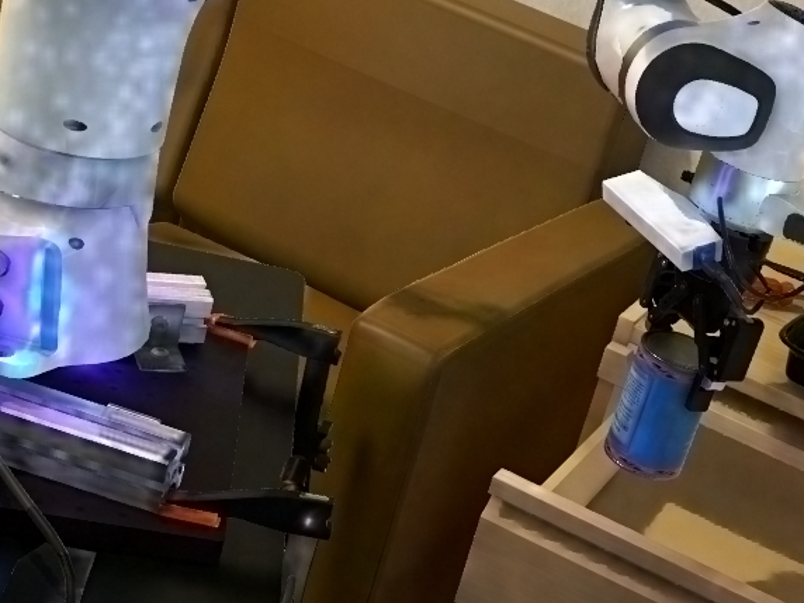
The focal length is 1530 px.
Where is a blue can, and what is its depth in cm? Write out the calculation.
Position in the image: (647, 451)
Opposite edges: (636, 475), (686, 334)
Size in the image = √((686 − 636)² + (475 − 334)²) = 150 px
Actual size ≈ 13.4 cm
Distance from the camera = focal length × actual size / size in the image = 1530 × 13.4 / 150 = 136.7 cm
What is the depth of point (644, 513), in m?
1.57
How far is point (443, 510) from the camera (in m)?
1.60
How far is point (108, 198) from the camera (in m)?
0.96
